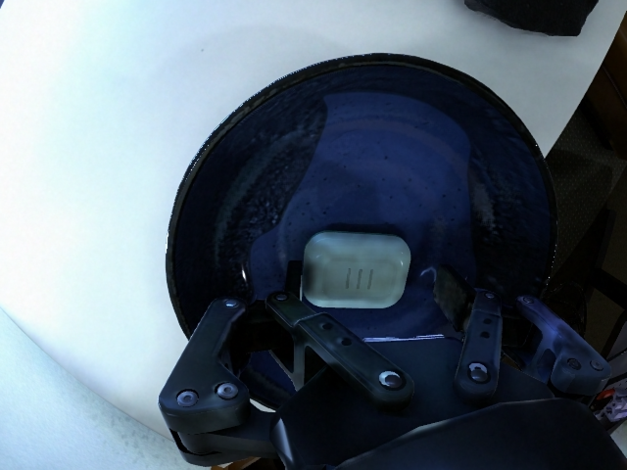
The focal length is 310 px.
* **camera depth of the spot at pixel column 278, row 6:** 143 mm
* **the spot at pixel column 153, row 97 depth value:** 159 mm
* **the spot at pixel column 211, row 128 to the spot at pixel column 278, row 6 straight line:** 83 mm
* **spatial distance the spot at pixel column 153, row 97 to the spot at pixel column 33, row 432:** 308 mm
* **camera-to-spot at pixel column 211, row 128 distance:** 167 mm
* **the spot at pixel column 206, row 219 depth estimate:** 140 mm
